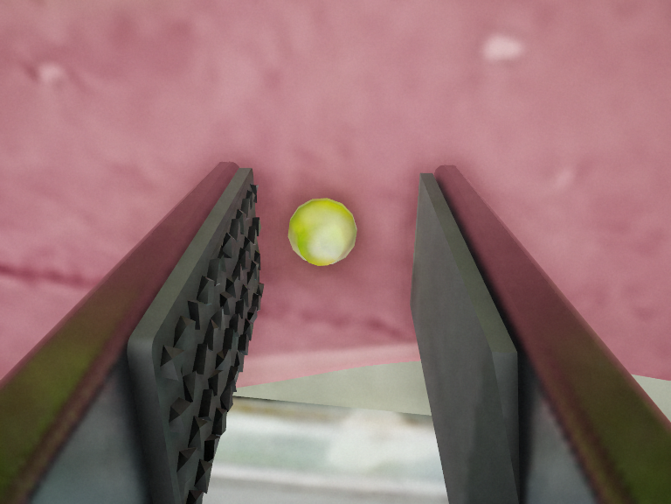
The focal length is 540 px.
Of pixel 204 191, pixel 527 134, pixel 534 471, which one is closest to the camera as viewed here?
pixel 534 471

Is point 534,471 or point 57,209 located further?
point 57,209

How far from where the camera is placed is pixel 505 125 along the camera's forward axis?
94 millimetres

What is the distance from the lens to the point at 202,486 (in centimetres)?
5.6

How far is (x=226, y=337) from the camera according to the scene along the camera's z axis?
69 millimetres

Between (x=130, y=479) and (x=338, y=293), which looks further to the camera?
(x=338, y=293)

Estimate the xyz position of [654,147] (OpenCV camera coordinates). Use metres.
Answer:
(0.056, -0.018, 0.095)

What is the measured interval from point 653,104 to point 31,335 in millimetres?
126

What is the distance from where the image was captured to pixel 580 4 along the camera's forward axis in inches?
3.39

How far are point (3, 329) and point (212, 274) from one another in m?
0.077

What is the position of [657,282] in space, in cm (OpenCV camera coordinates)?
(6.3, 0.6, 10.6)

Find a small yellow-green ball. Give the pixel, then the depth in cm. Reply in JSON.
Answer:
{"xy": [320, 221], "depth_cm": 9.5}

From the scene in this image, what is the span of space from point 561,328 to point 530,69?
0.061 m

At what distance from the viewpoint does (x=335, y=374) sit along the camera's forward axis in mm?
120

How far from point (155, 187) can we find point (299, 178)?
2.7 cm

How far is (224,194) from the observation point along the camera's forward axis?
7.4cm

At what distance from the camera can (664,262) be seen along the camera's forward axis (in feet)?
0.343

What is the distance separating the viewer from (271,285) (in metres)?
0.106
